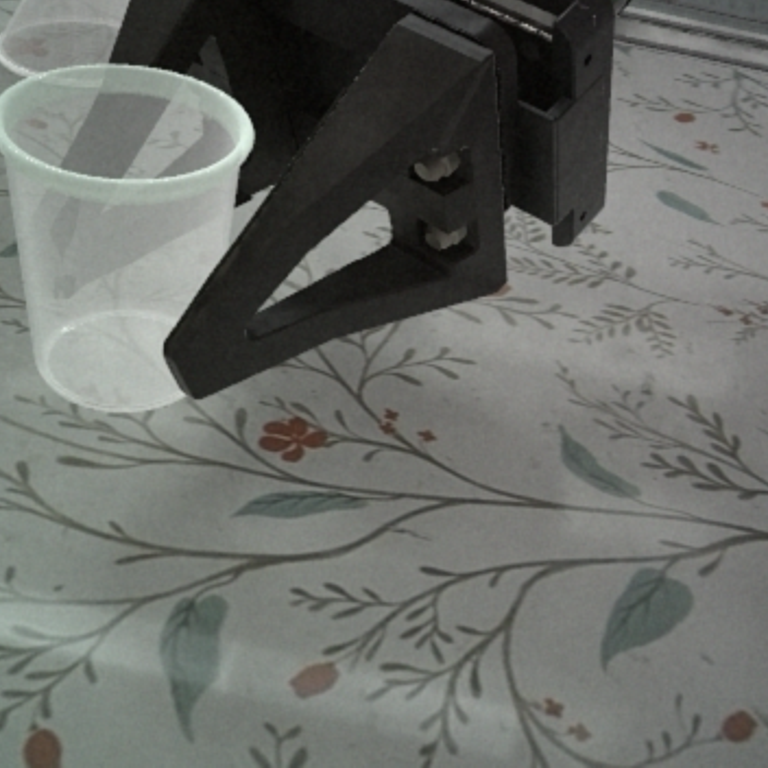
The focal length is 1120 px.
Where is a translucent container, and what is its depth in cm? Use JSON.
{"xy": [88, 201], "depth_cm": 18.4}
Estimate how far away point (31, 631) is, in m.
0.22
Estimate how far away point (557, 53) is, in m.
0.21
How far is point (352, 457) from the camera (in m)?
0.27
